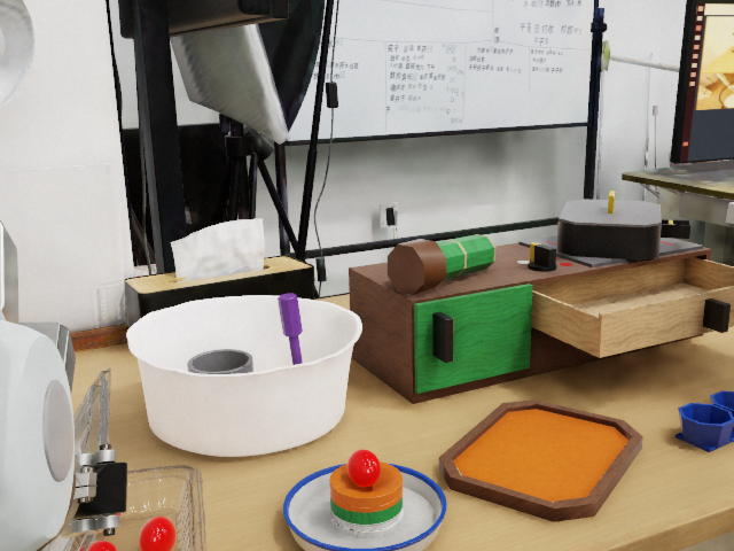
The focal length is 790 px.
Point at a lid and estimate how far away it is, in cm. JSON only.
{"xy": [635, 211], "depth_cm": 96.9}
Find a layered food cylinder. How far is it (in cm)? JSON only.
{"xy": [367, 511], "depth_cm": 58.1}
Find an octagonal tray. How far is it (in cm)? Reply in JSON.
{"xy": [549, 479], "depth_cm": 65.5}
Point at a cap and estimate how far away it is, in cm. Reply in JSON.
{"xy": [404, 270], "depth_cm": 80.7}
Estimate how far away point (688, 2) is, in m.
1.920
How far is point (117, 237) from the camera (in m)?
0.987
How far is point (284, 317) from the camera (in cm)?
77.4
